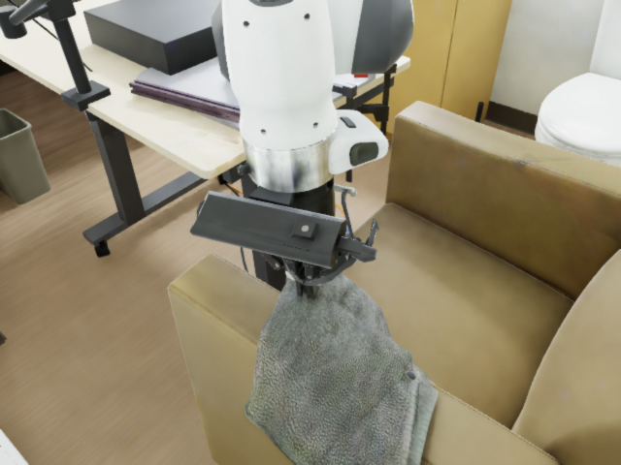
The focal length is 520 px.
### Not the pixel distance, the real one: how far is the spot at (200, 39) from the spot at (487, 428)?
approx. 1085 millimetres

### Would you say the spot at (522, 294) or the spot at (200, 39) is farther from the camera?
the spot at (200, 39)

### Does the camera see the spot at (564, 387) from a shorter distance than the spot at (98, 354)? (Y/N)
Y

